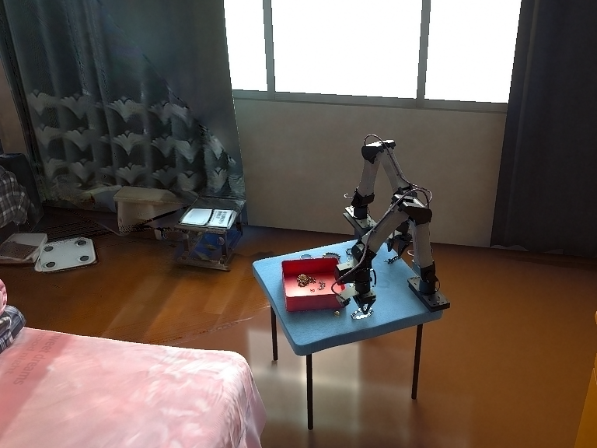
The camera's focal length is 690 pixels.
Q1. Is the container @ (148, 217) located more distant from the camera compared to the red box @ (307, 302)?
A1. Yes

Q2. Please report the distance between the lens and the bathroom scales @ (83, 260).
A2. 3.91 m

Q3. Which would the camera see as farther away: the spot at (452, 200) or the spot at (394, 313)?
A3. The spot at (452, 200)

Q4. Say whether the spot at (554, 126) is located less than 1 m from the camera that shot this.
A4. No

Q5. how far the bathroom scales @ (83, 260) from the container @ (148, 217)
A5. 0.44 m

